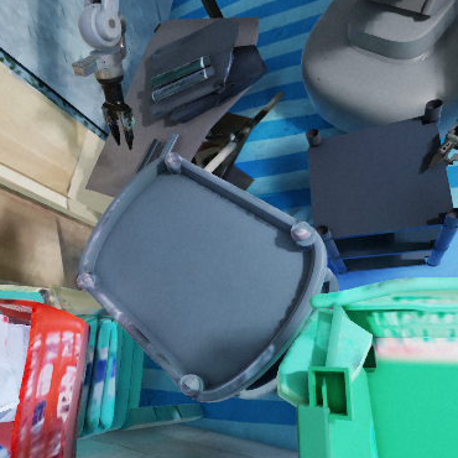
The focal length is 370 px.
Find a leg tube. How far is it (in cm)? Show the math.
Location: (203, 74)
Edges: (153, 97), (213, 70)
Size in pixels = √((213 - 153)² + (97 - 70)²) = 66 px
Real size ≈ 20.3 cm
Depth = focal length × real size / size in pixels = 370 × 20.3 / 66 = 113.8 cm
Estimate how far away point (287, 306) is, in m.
0.556
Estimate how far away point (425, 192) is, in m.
0.795
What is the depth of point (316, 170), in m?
0.919
